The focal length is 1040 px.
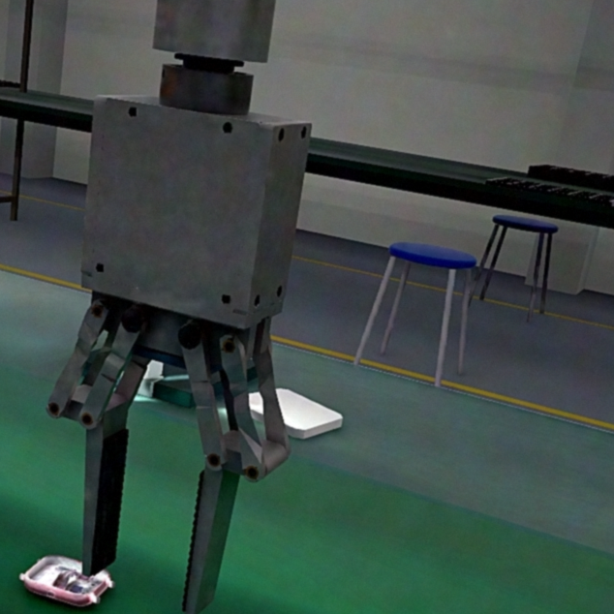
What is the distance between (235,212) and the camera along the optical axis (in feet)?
1.36

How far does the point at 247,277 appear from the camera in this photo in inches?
16.42

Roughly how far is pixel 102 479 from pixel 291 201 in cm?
15.7

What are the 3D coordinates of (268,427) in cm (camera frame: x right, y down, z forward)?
(-1.7, 5.4, 46.2)

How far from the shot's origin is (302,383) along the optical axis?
43.97 inches

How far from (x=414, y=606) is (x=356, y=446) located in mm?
291

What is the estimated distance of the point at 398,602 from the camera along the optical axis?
66.4cm

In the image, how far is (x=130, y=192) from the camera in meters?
0.43

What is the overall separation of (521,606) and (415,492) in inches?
7.21

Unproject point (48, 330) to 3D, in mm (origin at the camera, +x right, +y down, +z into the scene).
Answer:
(-292, 26, 1154)

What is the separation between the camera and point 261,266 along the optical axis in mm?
423

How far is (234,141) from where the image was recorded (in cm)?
40.9

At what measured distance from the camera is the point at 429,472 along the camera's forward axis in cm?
91.4

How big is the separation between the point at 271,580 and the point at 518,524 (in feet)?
0.83

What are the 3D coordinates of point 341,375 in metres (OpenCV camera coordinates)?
(0.038, 0.077, 1.172)

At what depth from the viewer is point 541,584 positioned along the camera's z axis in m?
0.73
